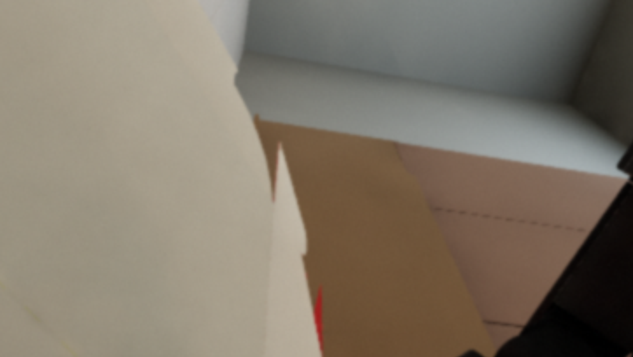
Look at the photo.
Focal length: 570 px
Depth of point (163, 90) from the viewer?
13.8 centimetres.
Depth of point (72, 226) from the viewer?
8.3 centimetres.
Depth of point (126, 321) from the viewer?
8.5 centimetres.
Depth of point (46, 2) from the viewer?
10.4 centimetres.
